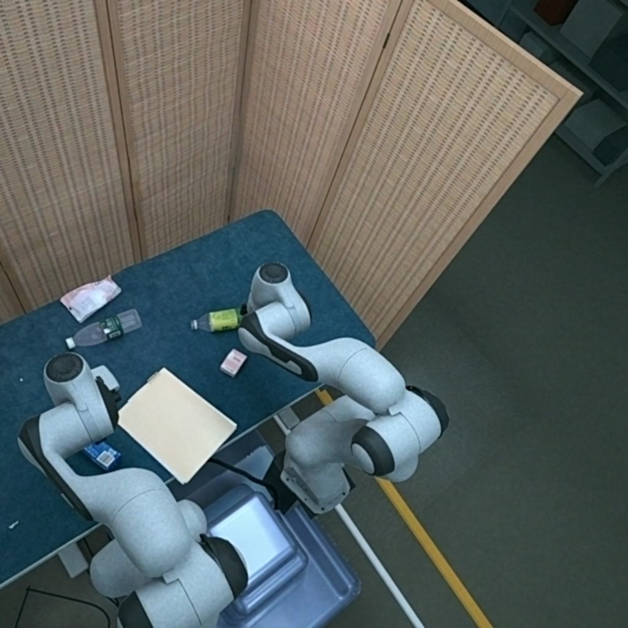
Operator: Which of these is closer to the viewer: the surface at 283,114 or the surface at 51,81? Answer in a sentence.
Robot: Of the surface at 283,114 and the surface at 51,81, the one in front from the camera's view is the surface at 51,81.
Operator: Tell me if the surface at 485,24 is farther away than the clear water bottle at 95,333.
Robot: No
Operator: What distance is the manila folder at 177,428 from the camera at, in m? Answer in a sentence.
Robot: The photo places the manila folder at 177,428 at a depth of 1.70m.
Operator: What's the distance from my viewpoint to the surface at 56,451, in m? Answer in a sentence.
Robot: From where the picture was taken, the surface at 56,451 is about 1.05m away.
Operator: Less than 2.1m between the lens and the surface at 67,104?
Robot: Yes
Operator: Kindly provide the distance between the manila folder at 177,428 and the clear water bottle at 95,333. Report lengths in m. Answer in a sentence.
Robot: Between the manila folder at 177,428 and the clear water bottle at 95,333, the distance is 0.38m.
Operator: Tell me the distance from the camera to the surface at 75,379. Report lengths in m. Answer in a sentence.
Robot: In this image, the depth of the surface at 75,379 is roughly 1.08m.
